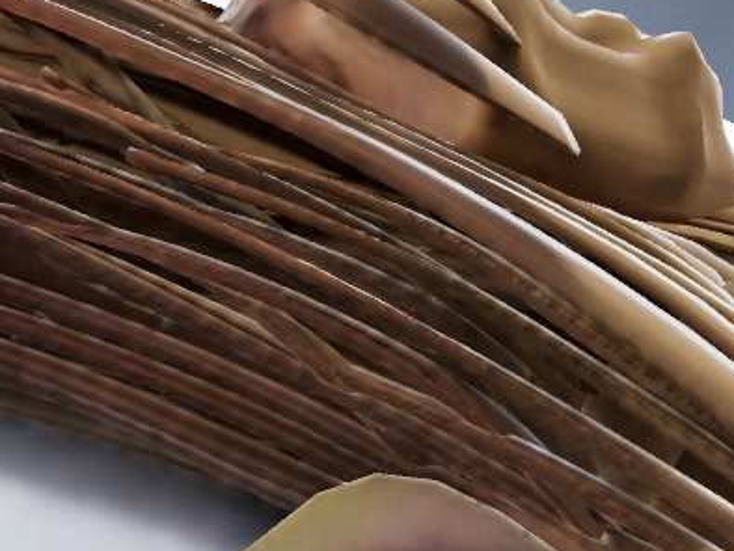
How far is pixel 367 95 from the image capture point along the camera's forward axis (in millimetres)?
179

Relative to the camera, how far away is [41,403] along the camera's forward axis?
13.6 centimetres

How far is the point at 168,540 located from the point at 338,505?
56 mm

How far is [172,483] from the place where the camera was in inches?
5.49

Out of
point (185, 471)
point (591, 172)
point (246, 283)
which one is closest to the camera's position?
point (246, 283)

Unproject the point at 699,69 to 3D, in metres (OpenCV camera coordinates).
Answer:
(0.138, -0.090, 0.221)

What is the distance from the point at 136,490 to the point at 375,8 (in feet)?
0.462

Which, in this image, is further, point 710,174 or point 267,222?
point 710,174

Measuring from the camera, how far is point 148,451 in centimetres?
13.9

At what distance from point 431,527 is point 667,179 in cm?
17.2

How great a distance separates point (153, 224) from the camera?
0.140 metres

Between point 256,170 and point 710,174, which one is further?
point 710,174

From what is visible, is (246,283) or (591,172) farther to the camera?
(591,172)

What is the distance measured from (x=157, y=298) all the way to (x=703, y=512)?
0.416 feet

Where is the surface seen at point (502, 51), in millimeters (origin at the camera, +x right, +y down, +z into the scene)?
(48, -85, 181)

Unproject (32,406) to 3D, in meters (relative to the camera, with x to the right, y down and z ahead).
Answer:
(-0.096, 0.037, 0.134)

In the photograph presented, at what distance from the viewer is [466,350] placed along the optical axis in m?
0.126

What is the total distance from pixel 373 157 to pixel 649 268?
0.072 meters

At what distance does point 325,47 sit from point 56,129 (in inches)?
3.91

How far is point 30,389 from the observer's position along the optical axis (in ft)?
0.423

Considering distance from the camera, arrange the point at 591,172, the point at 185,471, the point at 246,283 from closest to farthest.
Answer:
1. the point at 246,283
2. the point at 185,471
3. the point at 591,172

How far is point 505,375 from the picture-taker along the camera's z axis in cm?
12.6

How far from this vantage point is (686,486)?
0.125 m
